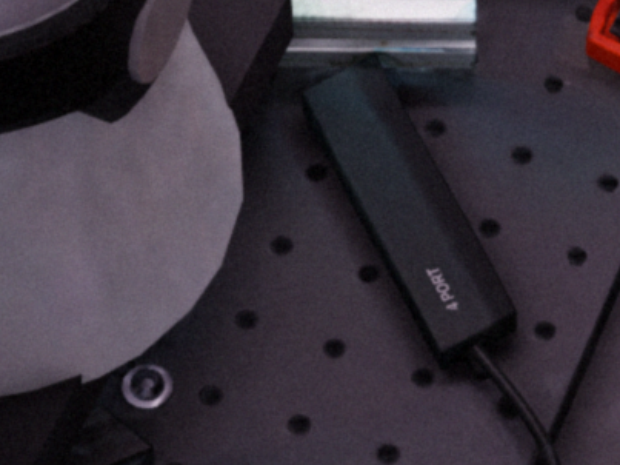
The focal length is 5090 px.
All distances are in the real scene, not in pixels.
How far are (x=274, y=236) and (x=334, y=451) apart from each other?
2.76 inches

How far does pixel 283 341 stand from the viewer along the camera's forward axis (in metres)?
1.372

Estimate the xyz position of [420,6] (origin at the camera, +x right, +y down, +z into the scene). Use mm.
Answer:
(30, -62, 1399)

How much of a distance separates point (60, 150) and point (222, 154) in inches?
3.57

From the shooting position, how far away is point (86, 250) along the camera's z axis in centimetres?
128.8

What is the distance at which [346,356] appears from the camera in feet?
4.491

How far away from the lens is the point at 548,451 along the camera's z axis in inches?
52.71

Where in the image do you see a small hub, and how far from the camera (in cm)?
[446,301], 136.5 cm

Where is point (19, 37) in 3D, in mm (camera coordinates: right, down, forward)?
(-69, -46, 1210)

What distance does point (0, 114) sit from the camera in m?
1.227

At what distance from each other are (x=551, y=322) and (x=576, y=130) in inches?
2.47

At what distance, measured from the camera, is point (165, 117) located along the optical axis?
128.8cm

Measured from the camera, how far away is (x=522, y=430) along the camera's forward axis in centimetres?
135.5

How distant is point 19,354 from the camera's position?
130.4cm

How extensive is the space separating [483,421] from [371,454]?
3.2 centimetres
